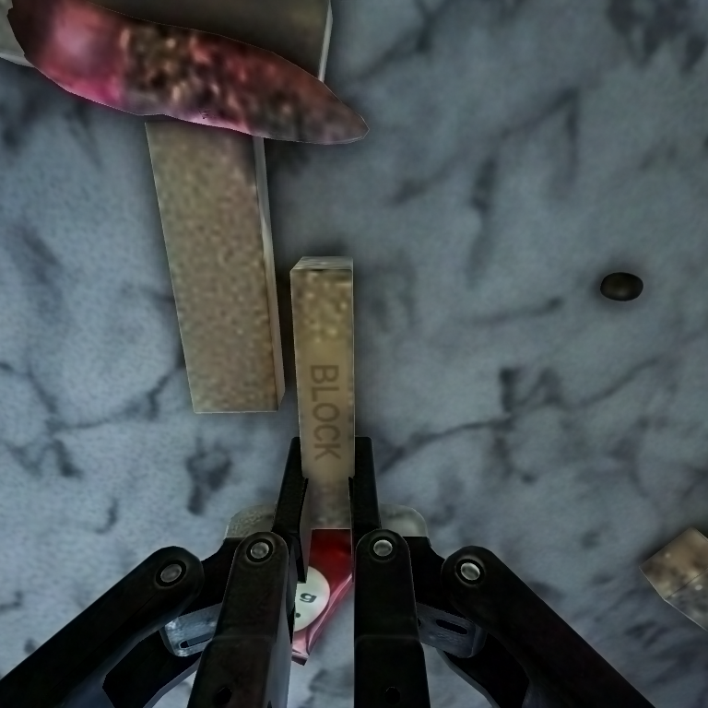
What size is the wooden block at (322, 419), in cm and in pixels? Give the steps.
Actual size ≈ 7.7 cm
Opposite edges: (321, 256), (324, 529)
Size in the image = √((324 - 321)² + (529 - 256)²) = 273 px
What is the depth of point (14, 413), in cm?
14.1
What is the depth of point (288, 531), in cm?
10.5
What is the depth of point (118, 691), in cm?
9.1
